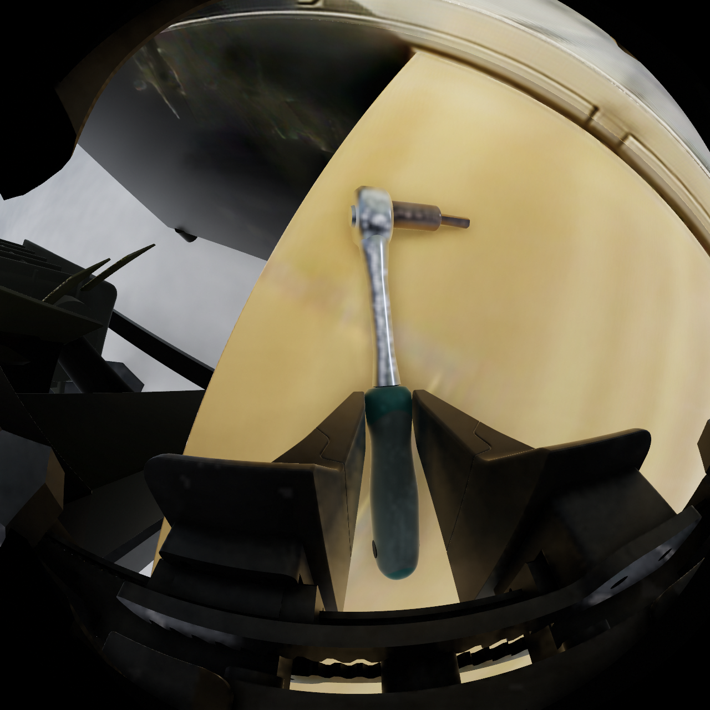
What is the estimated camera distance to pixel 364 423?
0.10 metres

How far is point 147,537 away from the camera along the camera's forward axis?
1.202 feet

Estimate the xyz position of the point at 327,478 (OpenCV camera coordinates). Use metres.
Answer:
(-0.004, 0.019, 0.044)

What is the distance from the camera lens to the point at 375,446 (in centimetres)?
10.3

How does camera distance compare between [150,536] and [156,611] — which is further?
[150,536]

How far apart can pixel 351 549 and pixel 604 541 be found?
0.211ft

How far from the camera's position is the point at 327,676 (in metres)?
0.03

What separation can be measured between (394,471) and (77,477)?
0.12 metres

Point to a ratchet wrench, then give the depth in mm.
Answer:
(401, 519), 96 mm

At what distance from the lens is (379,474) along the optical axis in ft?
0.33

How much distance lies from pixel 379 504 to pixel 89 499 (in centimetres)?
10.6

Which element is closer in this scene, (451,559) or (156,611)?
(156,611)

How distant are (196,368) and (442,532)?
89.3 centimetres

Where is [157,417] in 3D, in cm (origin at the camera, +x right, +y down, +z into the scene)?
(-21.3, 6.8, 27.6)

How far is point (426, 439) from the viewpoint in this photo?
0.09 meters

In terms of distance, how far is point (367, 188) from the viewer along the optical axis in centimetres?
10.6

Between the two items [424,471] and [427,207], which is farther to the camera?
[427,207]

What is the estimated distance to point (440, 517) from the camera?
0.08 metres
